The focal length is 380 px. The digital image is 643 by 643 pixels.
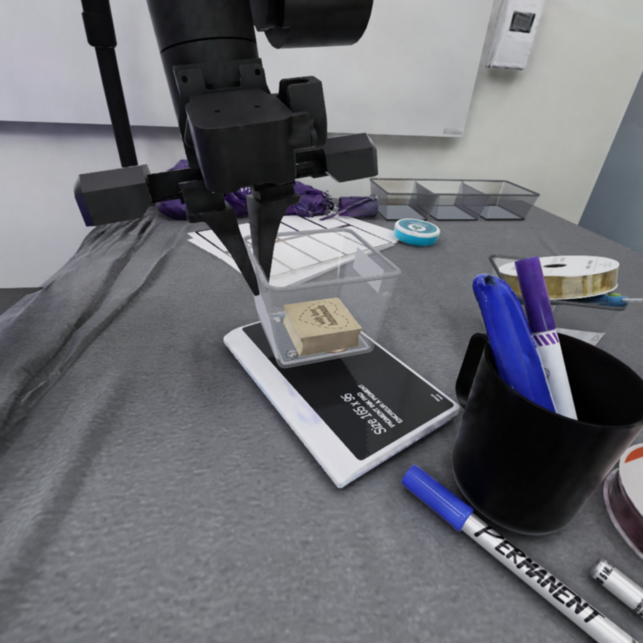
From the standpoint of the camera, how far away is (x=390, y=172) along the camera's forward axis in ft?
2.861

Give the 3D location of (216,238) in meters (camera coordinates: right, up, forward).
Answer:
(-0.169, 0.132, 0.613)

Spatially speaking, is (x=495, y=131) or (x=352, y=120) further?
(x=495, y=131)

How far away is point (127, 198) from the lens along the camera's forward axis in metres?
0.217

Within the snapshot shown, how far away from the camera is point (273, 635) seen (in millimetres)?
189

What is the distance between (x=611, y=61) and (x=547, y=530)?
1030mm

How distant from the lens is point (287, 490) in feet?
0.835

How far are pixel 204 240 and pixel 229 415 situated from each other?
14.77 inches

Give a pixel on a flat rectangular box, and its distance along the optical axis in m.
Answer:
(353, 416), 0.289 m

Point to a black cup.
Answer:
(552, 457)

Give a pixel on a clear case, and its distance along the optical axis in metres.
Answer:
(301,306), 0.259 metres

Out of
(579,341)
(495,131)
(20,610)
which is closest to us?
(20,610)

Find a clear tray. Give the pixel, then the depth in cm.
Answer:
[441, 199], 74.0 cm

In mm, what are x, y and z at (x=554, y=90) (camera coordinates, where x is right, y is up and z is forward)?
(507, 505, 834)

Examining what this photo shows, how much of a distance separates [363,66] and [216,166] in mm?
700

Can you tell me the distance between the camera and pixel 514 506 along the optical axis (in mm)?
219

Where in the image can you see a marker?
[507,554]

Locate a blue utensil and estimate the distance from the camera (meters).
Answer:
(510,359), 0.215 meters

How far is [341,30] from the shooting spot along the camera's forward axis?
0.244m

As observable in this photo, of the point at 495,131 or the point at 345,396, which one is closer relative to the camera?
the point at 345,396

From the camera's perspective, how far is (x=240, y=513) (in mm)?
240

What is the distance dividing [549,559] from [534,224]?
2.392 ft

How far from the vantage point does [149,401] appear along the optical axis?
1.034 feet
